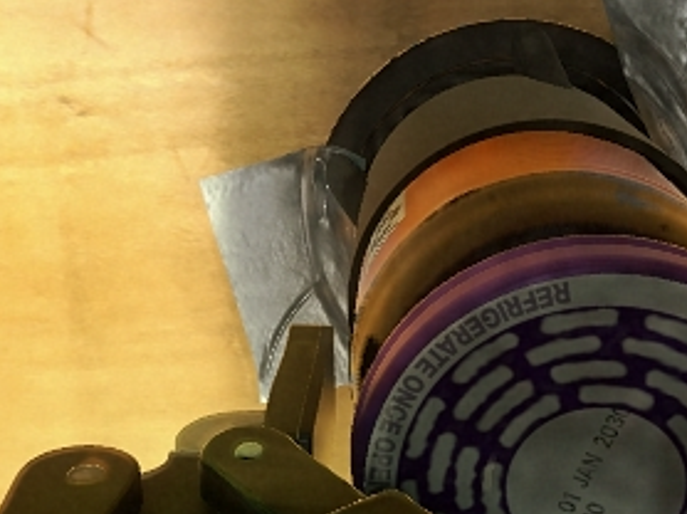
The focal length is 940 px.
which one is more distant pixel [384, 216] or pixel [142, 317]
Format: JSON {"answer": "pixel [142, 317]"}
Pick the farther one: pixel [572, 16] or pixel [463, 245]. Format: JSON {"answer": "pixel [572, 16]"}
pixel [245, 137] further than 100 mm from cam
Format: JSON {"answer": true}
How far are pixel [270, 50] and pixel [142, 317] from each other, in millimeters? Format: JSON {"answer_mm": 86}
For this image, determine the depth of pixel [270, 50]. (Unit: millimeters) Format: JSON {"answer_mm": 245}
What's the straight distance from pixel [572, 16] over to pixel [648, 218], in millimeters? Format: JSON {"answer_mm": 116}
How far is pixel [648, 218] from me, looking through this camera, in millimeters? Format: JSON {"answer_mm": 136}
